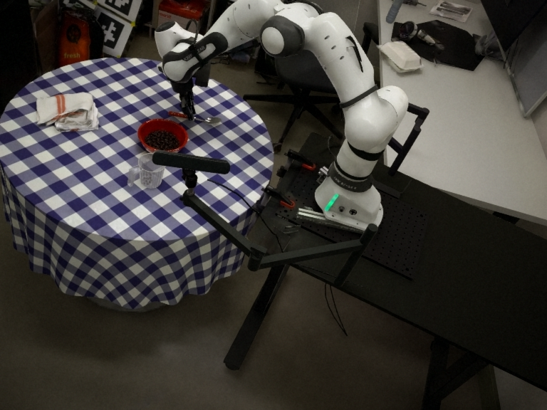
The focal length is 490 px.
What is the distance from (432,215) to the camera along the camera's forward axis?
66.32 inches

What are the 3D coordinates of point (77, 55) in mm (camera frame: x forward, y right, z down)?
(2818, -1120, -856)

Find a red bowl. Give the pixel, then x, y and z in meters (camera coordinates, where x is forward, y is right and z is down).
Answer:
(152,123), at (1.679, -0.413, -0.277)

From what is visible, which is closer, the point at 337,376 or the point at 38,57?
the point at 337,376

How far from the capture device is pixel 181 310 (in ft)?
6.938

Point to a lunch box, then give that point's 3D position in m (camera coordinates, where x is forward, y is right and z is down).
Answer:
(400,58), at (2.355, 0.606, -0.698)

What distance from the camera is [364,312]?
2336 millimetres

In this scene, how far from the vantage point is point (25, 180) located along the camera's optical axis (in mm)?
1453

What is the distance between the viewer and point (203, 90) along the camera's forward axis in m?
1.950

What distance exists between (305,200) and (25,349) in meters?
1.209

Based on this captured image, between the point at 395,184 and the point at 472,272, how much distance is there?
396 mm

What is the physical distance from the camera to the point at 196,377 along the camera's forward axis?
1943 millimetres

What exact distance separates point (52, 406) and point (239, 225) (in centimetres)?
94.4

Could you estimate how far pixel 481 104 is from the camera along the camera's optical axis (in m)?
2.393

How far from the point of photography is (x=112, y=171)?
155.6 centimetres

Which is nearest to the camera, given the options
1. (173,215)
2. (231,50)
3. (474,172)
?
(173,215)

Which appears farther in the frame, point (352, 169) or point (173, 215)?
point (173, 215)

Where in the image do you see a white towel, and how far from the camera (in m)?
[74, 119], 1.620 m

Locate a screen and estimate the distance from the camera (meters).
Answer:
[512,23], 2.490 meters

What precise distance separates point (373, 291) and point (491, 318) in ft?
1.194

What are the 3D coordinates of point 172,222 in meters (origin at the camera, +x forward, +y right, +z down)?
(1.483, -0.303, 0.052)
